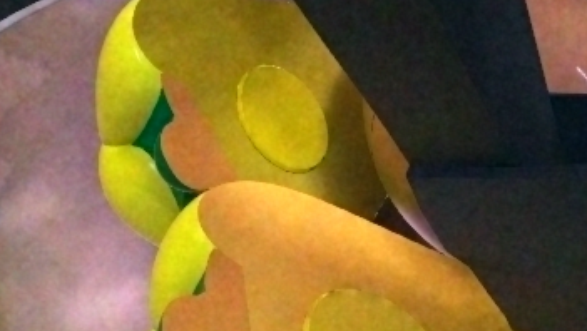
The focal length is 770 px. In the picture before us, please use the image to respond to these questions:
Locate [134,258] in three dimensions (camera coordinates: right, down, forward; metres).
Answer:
(-0.026, 0.015, 0.123)

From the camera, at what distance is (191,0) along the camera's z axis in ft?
0.37

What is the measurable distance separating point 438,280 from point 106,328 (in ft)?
0.16

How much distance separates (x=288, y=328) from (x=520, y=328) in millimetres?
26

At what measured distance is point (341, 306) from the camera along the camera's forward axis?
0.277 ft

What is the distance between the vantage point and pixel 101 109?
0.11 metres

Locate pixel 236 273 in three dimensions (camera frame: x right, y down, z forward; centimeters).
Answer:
(-0.6, 1.1, 8.2)

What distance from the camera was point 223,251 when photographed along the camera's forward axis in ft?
0.27

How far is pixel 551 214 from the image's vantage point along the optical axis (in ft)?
0.20

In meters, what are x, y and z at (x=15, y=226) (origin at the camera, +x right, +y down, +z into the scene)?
(-0.044, 0.010, 0.119)

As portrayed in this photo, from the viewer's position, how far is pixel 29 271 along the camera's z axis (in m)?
0.12

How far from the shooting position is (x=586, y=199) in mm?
58

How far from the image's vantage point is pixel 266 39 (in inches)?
4.76

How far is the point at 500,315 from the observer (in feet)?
0.32
